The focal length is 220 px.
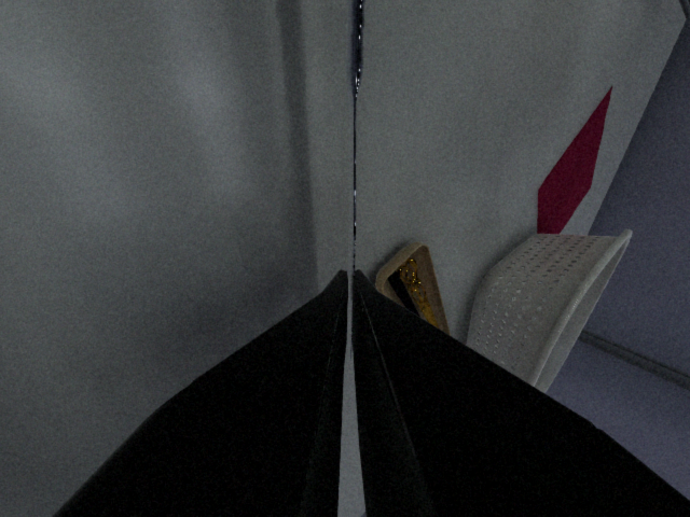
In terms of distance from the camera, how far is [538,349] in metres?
0.225

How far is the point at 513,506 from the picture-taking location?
0.017 metres

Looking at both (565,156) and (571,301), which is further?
(565,156)

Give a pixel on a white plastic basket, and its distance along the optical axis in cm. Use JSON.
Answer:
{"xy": [535, 260], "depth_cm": 26.6}

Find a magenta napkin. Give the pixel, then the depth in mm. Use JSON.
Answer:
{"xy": [565, 180], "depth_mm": 331}

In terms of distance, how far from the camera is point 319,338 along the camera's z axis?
1.57 inches

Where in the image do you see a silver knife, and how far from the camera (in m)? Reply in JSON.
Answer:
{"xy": [353, 52], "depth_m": 0.062}

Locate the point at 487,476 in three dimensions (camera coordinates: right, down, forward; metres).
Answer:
(0.012, 0.019, 0.019)

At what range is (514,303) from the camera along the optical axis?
24.3 centimetres

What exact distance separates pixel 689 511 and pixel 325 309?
0.047 meters

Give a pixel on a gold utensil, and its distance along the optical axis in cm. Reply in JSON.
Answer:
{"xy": [423, 307], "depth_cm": 19.6}

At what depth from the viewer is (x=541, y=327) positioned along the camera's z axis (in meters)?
0.220

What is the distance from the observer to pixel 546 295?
0.735ft

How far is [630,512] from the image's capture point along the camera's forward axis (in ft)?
0.054

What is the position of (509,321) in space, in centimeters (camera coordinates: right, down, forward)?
(18.4, 7.1, 24.7)

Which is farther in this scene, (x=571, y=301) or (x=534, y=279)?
(x=534, y=279)

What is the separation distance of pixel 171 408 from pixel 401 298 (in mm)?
170

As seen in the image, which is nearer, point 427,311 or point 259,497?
point 259,497

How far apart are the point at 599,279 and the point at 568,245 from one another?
0.125 m

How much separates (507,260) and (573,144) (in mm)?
186

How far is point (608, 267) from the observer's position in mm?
315
